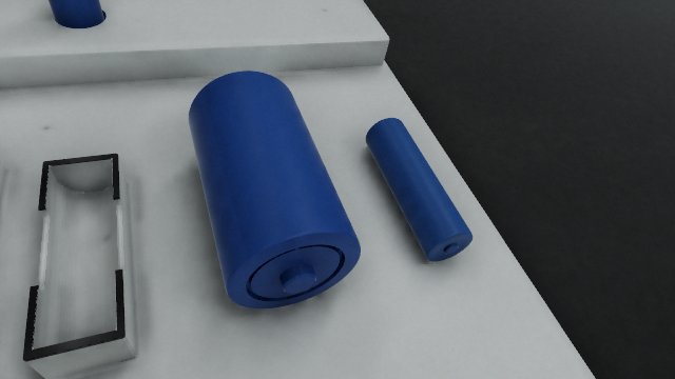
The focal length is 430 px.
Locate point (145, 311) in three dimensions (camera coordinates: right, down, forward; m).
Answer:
(-0.048, 0.030, 0.106)

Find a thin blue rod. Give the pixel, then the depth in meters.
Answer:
[404, 161], 0.135 meters

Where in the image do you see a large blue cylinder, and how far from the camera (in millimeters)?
(249, 123), 108 millimeters

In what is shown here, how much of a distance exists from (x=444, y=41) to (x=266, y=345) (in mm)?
191

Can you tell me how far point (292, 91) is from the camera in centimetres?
17.2

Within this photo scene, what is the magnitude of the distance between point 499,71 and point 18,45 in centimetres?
20.7

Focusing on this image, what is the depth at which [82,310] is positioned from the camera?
0.340ft

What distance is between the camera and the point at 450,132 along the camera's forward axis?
0.183 meters

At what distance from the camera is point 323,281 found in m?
0.111

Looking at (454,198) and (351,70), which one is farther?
(351,70)

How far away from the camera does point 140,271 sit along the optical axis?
0.370 ft

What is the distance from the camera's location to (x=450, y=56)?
0.736 feet

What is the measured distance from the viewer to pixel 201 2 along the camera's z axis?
0.178 m

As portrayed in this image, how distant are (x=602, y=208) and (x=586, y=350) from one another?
0.211 ft

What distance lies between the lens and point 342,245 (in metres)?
0.098

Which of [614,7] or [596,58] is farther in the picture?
[614,7]

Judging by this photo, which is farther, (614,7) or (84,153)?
(614,7)

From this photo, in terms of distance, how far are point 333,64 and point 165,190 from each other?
9.1 cm

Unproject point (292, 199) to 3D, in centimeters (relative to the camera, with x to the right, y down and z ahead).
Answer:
(-1.0, 0.2, 9.4)
